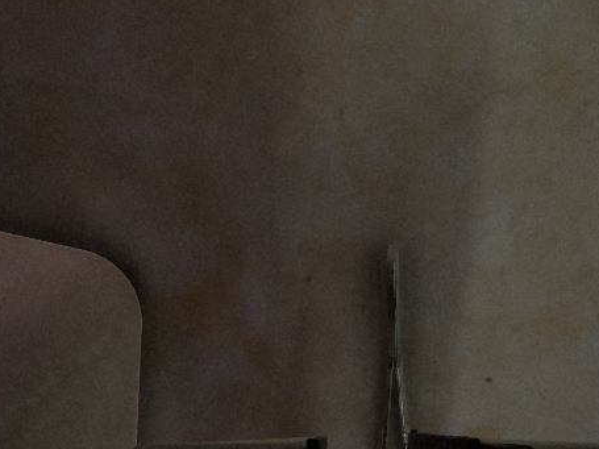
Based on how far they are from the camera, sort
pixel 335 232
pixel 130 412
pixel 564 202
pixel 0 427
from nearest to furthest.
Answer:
pixel 0 427 → pixel 564 202 → pixel 335 232 → pixel 130 412

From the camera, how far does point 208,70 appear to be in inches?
6.43

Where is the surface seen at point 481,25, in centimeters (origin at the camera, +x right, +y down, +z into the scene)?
(4.7, -5.2, 14.0)

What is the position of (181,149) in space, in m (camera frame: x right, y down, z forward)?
(-0.037, -0.023, 0.173)

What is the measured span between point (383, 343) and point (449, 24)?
0.095m

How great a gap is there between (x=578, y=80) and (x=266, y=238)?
0.322 feet

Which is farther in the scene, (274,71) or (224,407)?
(224,407)

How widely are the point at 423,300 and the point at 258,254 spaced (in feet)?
0.172

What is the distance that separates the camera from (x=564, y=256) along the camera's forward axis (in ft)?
0.496

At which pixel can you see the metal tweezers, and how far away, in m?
(391, 312), 0.159 m

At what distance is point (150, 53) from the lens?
0.167 meters

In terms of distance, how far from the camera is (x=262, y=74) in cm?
15.9

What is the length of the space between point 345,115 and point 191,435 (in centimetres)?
12.7

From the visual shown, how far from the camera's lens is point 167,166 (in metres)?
0.176

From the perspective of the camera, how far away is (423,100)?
0.490 ft

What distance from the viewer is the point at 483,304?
16.2 centimetres

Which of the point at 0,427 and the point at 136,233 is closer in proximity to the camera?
the point at 0,427

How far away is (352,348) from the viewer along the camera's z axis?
6.98 inches
